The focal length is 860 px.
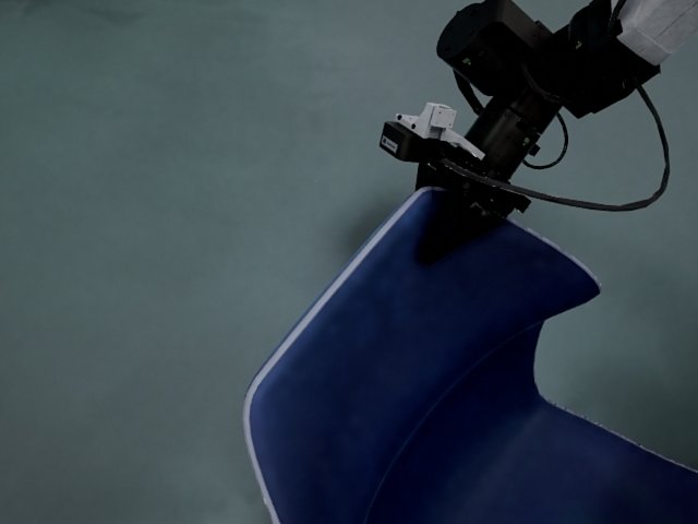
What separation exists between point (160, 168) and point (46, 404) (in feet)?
1.871

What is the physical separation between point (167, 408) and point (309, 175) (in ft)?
1.924

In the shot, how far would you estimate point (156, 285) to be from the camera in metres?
1.690

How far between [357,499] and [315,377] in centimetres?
12.7

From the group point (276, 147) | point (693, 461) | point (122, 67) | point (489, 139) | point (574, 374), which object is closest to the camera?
point (489, 139)

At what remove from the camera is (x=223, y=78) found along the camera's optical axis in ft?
6.589

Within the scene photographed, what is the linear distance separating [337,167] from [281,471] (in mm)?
1208

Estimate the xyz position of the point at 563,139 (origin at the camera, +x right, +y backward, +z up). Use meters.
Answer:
(0.463, -1.850, 0.265)

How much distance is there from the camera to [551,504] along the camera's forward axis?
968mm

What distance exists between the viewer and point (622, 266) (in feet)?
5.446

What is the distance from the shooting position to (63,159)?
6.196 ft

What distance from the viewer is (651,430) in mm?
1471

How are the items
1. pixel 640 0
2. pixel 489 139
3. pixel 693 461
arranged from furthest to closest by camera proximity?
pixel 693 461 → pixel 489 139 → pixel 640 0

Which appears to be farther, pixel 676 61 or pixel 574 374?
pixel 676 61

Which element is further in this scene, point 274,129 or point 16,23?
point 16,23

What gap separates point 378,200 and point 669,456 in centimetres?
74.2

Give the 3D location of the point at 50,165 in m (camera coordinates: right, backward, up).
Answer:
(-0.656, -1.882, 0.212)

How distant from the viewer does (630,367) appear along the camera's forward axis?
1540 millimetres

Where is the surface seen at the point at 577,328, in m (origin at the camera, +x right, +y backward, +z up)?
(0.424, -1.590, -0.123)

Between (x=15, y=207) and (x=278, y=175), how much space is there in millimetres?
562

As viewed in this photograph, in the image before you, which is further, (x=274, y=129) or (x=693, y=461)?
(x=274, y=129)

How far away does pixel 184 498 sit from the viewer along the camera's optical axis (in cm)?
144.5

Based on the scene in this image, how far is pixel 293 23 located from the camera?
2.103 metres
